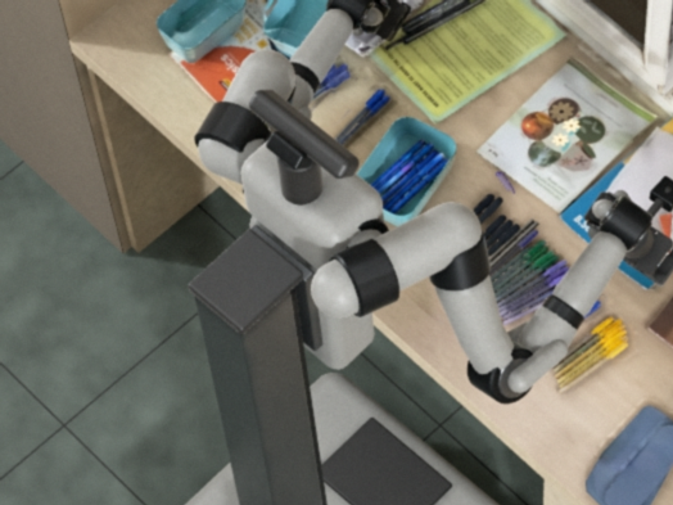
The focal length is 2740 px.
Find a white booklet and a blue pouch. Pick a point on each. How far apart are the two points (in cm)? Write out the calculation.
White booklet: at (573, 99), depth ≈ 457.9 cm
Blue pouch: at (618, 469), depth ≈ 424.3 cm
Offset across the image ≈ 60.0 cm
Depth offset = 457.9 − 424.3 = 33.6 cm
Total distance = √(offset across the image² + depth offset²) = √(60.0² + 33.6²) = 68.8 cm
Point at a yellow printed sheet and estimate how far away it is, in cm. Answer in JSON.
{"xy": [419, 66], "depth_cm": 462.2}
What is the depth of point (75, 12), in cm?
463.0
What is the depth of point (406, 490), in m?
4.833
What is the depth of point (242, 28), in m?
4.665
